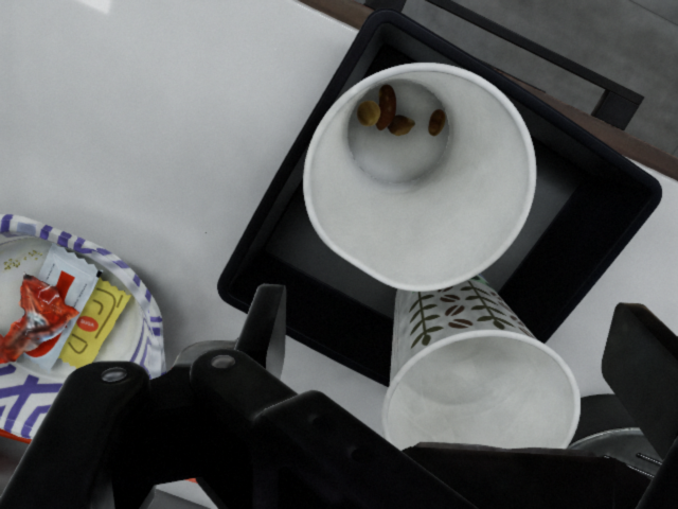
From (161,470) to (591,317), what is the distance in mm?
337

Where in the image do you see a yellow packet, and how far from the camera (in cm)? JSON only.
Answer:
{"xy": [88, 345], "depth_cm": 38.9}

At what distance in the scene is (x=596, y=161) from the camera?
30.7 centimetres

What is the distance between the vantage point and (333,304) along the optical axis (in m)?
0.37

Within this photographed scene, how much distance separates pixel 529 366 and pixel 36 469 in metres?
0.27

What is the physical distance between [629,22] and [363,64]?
1024 mm

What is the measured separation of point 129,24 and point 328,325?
197 mm

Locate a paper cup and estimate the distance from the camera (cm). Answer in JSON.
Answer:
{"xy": [449, 232], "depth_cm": 27.7}

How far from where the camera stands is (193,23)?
1.052 ft

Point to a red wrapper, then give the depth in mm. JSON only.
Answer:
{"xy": [37, 304], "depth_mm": 366}

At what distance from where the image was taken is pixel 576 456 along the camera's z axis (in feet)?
0.32

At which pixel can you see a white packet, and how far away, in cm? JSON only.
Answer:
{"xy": [78, 280], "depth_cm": 36.8}

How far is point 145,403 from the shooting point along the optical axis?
106 millimetres

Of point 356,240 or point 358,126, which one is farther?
point 358,126

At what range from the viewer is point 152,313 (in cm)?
34.5

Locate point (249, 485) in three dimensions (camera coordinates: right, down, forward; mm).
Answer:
(-17, 44, 115)

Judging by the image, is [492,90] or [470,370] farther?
[470,370]

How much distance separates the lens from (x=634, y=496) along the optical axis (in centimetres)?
8.8

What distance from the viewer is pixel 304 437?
0.09 metres

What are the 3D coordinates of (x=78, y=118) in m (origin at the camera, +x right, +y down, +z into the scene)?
(-0.147, -0.077, 0.340)

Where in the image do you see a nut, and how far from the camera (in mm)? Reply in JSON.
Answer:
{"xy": [436, 118], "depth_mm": 322}

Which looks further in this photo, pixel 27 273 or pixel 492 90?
pixel 27 273
